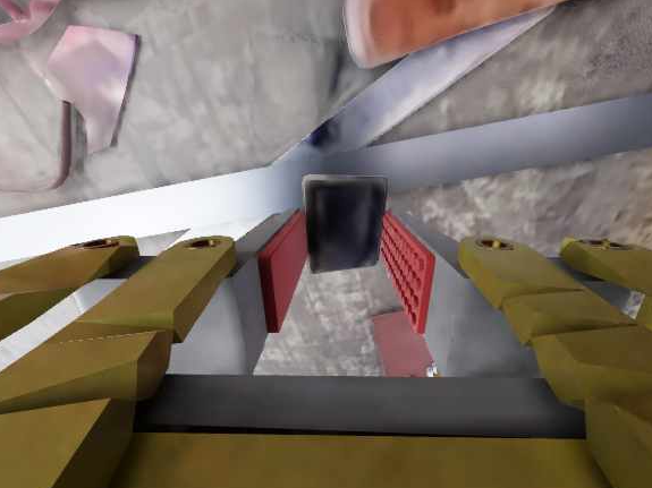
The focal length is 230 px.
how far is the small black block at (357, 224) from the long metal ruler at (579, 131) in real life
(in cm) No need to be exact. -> around 15 cm
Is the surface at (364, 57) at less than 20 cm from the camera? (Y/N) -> Y
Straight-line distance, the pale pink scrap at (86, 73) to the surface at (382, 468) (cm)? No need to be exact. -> around 21 cm
